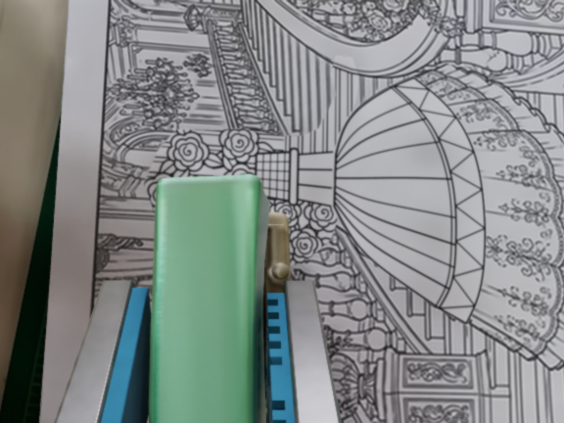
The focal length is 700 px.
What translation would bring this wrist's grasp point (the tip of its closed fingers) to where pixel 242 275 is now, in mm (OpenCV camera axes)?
(7, -12, -17)

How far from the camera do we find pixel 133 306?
0.417 feet

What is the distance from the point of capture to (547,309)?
26.4 cm

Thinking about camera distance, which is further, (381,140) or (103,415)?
(381,140)

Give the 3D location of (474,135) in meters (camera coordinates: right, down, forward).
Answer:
(0.072, -0.029, 0.269)

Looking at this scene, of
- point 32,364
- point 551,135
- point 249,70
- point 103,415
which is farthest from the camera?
point 551,135

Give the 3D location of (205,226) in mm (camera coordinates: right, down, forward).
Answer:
(-13, 3, 122)

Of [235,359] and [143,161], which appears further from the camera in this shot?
[143,161]

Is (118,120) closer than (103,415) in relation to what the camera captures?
No

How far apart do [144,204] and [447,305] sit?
0.114 m

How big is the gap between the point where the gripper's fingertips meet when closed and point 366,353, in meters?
0.119

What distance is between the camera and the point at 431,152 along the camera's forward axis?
10.41 inches

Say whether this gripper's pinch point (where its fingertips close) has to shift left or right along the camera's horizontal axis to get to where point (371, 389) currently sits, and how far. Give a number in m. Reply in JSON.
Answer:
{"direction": "right", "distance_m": 0.045}

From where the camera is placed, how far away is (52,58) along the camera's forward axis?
9.68 inches

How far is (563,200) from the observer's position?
0.272 meters

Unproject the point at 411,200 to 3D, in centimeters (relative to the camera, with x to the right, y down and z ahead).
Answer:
(4.7, -0.4, 26.0)

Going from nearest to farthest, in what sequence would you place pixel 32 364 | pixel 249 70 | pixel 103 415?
pixel 103 415
pixel 32 364
pixel 249 70

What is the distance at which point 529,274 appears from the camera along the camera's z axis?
265mm

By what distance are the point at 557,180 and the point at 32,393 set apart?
0.205 m

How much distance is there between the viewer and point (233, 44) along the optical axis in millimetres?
254

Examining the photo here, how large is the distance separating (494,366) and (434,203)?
6.2cm

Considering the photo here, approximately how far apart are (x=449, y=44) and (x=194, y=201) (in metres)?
0.182

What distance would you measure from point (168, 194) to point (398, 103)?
16.0 cm

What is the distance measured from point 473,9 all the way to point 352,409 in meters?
0.159

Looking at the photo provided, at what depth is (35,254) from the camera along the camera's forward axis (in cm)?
23.2

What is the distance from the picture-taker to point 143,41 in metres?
0.247

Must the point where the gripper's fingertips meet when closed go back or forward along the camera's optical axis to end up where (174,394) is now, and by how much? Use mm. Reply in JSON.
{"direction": "back", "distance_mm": 21}
